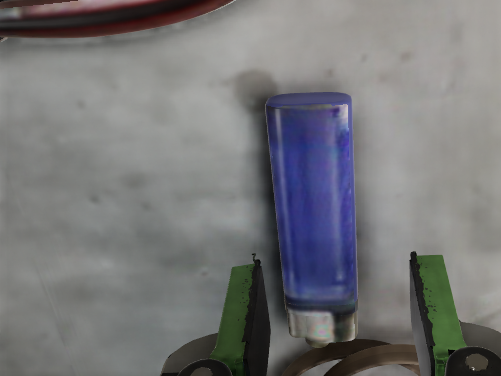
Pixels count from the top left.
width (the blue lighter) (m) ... 0.023
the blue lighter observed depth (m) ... 0.179
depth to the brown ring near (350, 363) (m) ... 0.187
